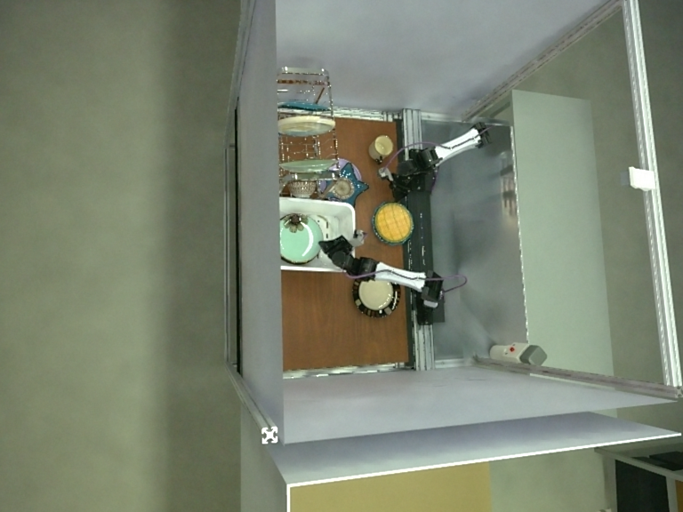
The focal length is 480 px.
1. depth of the cream mug @ column 377, row 153
Give it in meters. Return JSON.
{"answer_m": 2.10}
2. From the viewpoint of this shot, is the spot at pixel column 422, row 338 under 0.96 m away? Return JSON.
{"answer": false}
3. How far off is the yellow woven pattern plate @ column 388, row 217 from whoever took this picture (meters)? Return JSON.
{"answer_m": 2.14}
4. The teal plate @ column 289, row 104 is how far from the camera (meters)? Return JSON.
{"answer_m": 1.56}
5. Tell me which of the metal dish rack @ column 327, row 176 and the brown patterned bowl @ column 297, row 188 is more distant from the lens. Return JSON.
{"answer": "brown patterned bowl"}
6. Tell me the distance from the viewpoint to the spot at pixel column 346, row 199. Give it in meters. Return JSON.
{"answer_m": 2.07}
7. camera to the spot at pixel column 502, row 163 distance pls
Give it in meters. Return JSON.
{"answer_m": 2.37}
